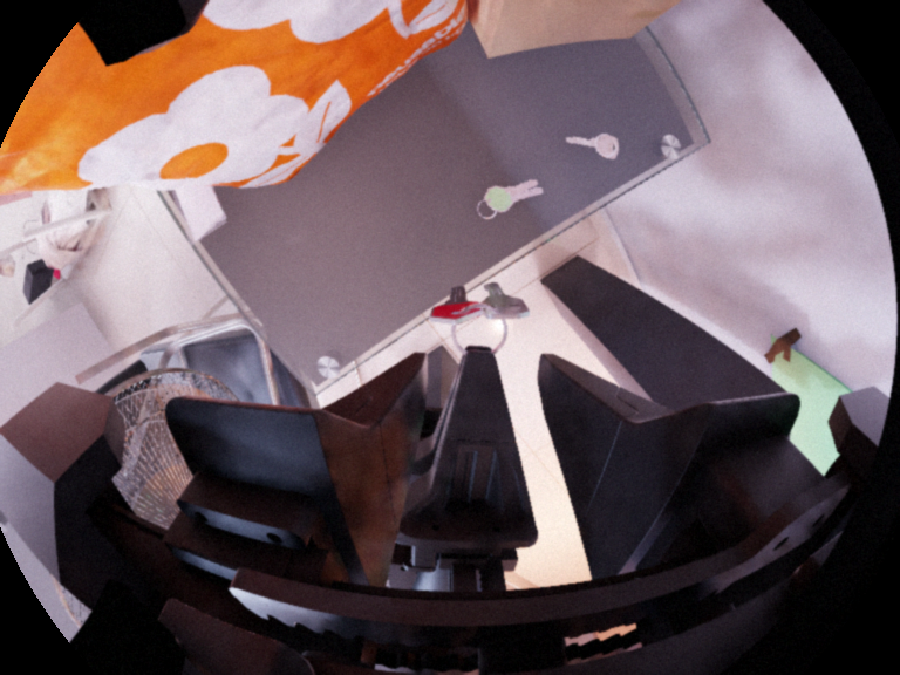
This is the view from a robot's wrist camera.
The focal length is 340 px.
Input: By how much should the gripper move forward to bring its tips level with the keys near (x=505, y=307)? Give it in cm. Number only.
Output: 2.6
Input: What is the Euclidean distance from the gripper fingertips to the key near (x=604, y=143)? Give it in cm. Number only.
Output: 31.0
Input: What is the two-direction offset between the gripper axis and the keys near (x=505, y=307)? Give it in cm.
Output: right by 1.0, up by 1.3
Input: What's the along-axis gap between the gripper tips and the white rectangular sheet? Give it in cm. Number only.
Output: 23.1
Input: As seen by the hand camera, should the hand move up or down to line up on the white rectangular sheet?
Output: up
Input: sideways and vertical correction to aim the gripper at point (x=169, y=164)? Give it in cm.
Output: left by 18.6, up by 9.8
